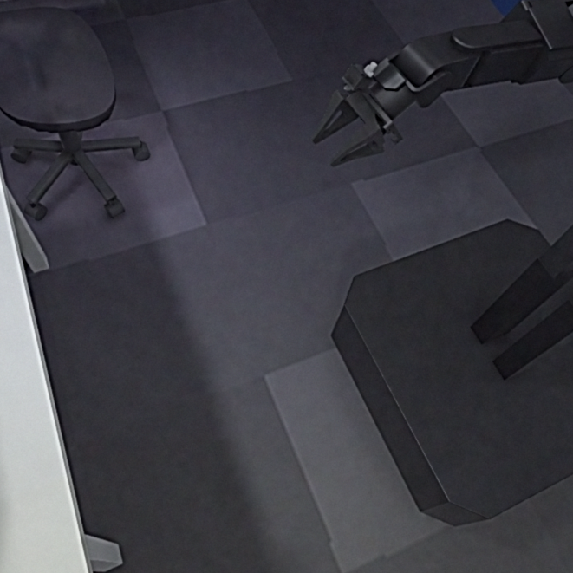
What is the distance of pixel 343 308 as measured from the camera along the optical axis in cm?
141.3

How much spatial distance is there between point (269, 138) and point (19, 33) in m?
0.841

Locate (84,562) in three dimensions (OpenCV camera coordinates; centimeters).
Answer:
(-23.5, 31.7, 67.8)

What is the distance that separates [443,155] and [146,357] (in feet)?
3.981

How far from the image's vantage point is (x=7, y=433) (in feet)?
2.393

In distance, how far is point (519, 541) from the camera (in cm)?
144.7

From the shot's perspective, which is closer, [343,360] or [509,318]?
[509,318]

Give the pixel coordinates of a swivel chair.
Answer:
(43, 48)

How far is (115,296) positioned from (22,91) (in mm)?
603

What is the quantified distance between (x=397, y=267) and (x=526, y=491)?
22.51 inches

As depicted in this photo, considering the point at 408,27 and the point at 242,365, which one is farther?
the point at 408,27

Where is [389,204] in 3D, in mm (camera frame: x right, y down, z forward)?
(339, -276, 1858)

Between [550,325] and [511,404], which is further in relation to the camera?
[511,404]

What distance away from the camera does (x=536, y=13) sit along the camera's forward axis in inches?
31.57

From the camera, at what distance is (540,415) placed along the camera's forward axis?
1.326 meters

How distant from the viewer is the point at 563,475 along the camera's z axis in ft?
4.176

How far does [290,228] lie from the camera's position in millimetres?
1782

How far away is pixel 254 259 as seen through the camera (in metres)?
1.720
